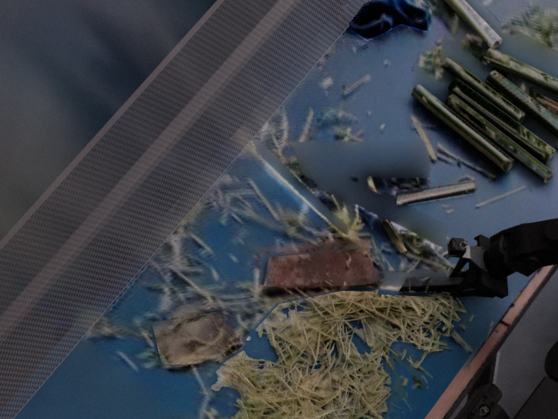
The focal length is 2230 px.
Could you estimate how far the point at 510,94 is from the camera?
13.502 feet

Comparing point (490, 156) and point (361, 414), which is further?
point (490, 156)

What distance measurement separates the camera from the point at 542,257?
12.416 feet

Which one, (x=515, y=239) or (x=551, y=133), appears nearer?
(x=515, y=239)

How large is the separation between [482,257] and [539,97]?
42.9cm

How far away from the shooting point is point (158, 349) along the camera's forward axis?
3.87 meters

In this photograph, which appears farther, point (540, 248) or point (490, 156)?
point (490, 156)

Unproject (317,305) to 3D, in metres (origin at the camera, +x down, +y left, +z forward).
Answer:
(0.168, -0.068, 3.908)

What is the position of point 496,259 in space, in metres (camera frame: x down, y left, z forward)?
(0.085, -0.372, 3.813)

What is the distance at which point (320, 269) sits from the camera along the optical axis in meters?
3.94

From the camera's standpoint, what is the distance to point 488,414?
343.4cm

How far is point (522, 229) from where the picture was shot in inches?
149.42

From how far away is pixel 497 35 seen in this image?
4194 mm

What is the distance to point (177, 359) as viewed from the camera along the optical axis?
12.642 feet

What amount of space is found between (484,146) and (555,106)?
0.17 metres

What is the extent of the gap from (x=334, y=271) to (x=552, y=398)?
23.23 inches

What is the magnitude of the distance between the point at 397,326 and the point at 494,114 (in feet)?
1.55
